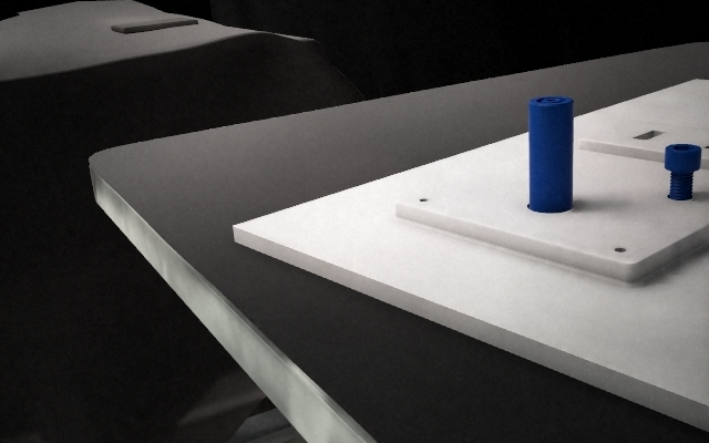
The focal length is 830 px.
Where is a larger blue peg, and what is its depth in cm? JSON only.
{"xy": [545, 119], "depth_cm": 30.1}
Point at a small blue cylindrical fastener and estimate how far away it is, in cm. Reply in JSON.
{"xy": [679, 168], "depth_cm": 30.9}
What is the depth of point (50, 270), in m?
1.15
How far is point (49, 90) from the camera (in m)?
1.11
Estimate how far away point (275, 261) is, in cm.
32.6
